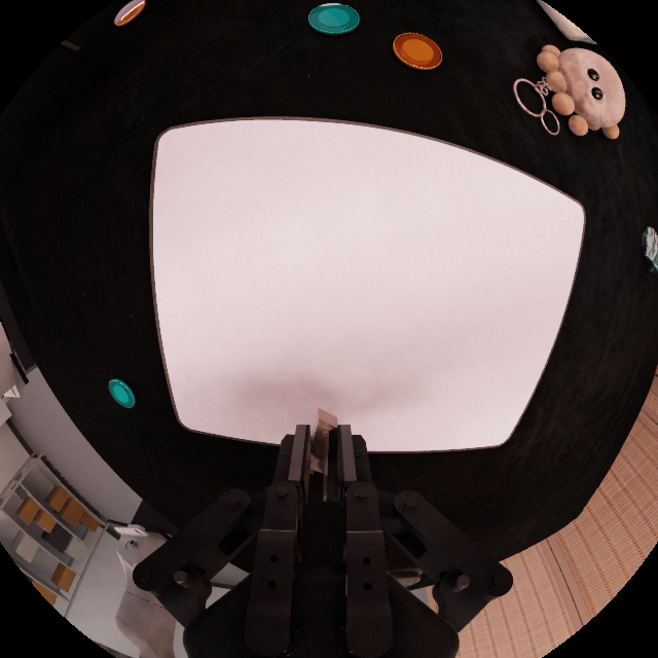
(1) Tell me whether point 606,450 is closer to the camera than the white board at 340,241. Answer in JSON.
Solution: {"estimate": false}
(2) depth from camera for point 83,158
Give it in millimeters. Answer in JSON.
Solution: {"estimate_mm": 113}
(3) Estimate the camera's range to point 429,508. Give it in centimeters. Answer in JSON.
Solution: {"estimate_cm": 8.1}
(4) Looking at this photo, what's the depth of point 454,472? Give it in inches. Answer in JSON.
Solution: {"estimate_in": 9.0}
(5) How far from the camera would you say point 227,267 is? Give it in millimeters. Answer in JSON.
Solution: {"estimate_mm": 148}
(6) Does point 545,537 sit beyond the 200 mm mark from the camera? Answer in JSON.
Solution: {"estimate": true}
